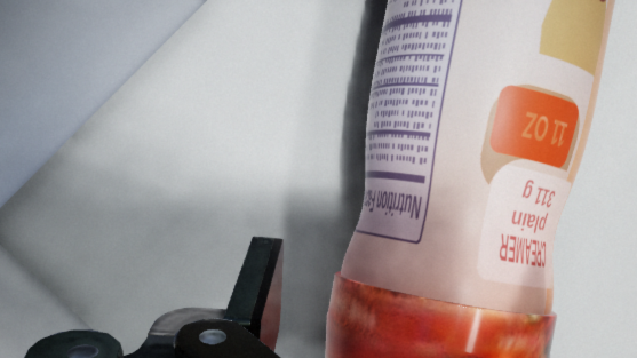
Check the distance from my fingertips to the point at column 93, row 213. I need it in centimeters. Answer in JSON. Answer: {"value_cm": 15.6}
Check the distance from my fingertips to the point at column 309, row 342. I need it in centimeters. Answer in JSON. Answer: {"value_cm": 12.1}
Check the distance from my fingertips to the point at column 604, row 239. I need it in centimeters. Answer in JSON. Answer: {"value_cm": 14.3}
